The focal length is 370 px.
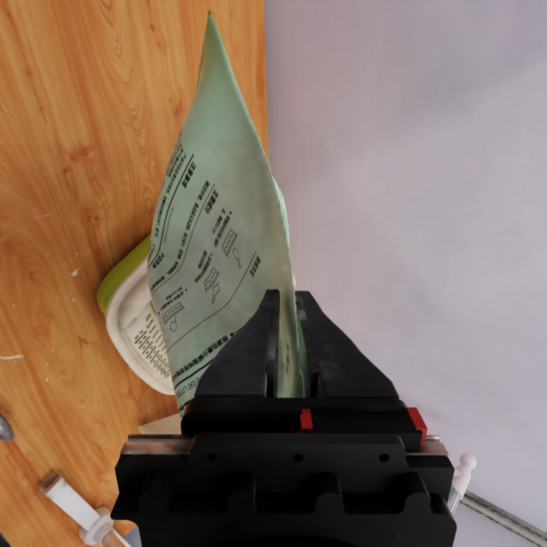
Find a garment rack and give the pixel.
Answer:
(91, 529)

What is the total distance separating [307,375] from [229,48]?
69.3 cm

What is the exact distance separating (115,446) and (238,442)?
2.441ft

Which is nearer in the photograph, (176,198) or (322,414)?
(322,414)

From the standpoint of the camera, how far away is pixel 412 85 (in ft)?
1.999

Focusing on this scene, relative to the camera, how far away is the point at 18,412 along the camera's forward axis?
532 mm

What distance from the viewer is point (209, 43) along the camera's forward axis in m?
0.250

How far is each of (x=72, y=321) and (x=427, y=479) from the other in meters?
0.581

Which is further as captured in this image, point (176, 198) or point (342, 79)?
point (342, 79)

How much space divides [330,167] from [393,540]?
0.733 metres

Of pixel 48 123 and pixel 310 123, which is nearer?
pixel 48 123

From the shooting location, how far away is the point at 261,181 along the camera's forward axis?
192 mm

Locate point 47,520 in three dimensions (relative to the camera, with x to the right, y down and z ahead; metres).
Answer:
(-0.380, 0.415, 0.626)

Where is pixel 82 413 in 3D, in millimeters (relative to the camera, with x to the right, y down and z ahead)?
(-319, 234, 623)

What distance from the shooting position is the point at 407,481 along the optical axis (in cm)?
8.6

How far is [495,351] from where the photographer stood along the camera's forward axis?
72.2cm

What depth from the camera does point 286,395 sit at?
0.682 ft

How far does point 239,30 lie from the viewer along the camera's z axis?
0.664 m
